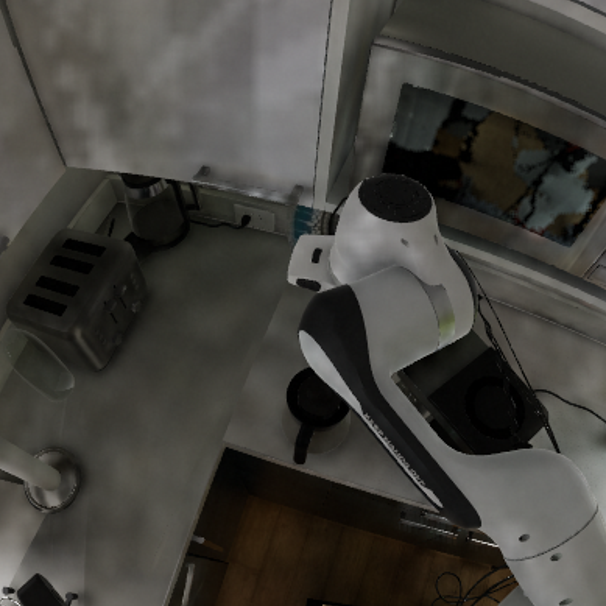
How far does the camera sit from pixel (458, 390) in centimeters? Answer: 72.9 centimeters
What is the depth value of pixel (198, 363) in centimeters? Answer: 112.0 centimeters
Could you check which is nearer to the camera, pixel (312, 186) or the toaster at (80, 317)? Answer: Pixel (312, 186)
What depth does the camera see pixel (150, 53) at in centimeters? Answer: 56.1 centimeters
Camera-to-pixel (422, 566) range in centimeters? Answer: 163.2 centimeters
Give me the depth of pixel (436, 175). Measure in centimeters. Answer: 60.5 centimeters
